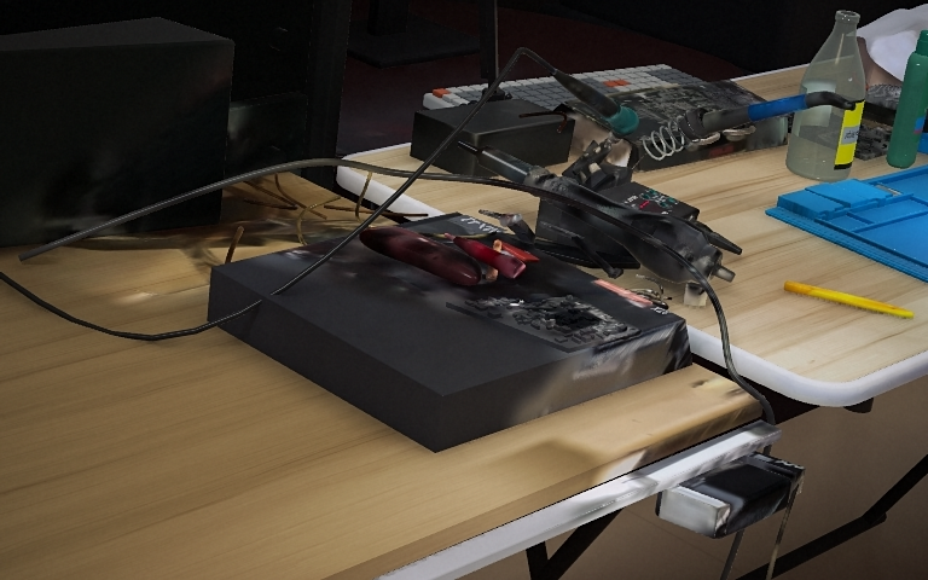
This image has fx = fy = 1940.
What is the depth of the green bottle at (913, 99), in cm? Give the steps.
Actual size ~ 12.1 cm
Opposite edges: (899, 167), (923, 55)
Size in the image = sqrt((923 - 899)**2 + (167 - 55)**2) = 115 px
Distance from the camera = focal length * actual size / size in the image = 1940 * 12.1 / 115 = 204.1 cm
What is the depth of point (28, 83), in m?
1.57
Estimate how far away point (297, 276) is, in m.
1.48
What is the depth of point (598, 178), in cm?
172.6
